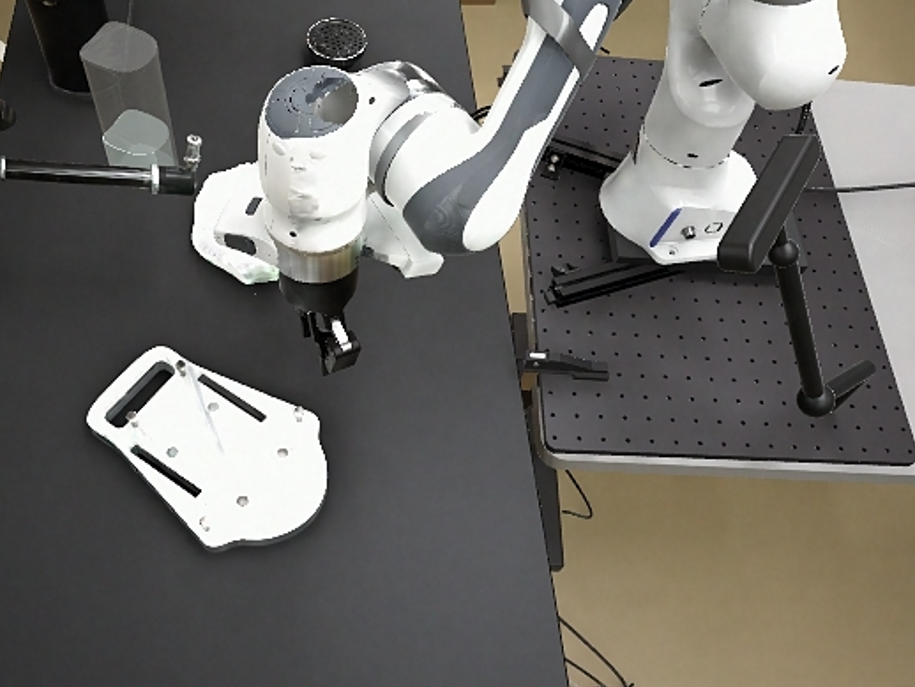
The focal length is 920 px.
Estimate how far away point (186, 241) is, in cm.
119.8
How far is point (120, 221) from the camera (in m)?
1.205
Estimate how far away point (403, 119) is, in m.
0.721
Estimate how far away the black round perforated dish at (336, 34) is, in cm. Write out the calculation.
Physical size ≈ 8.9 cm
Opposite edges: (307, 37), (365, 49)
Size in the image = √((365 − 307)² + (49 − 37)²) = 59 px
Depth = focal length × physical size / size in the image = 920 × 8.9 / 59 = 138.8 cm
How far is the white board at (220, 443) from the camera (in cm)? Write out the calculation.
Physical size ≈ 16.8 cm
Opposite edges: (162, 500), (271, 395)
Size in the image = √((271 − 162)² + (500 − 395)²) = 151 px
Depth = focal length × physical size / size in the image = 920 × 16.8 / 151 = 102.4 cm
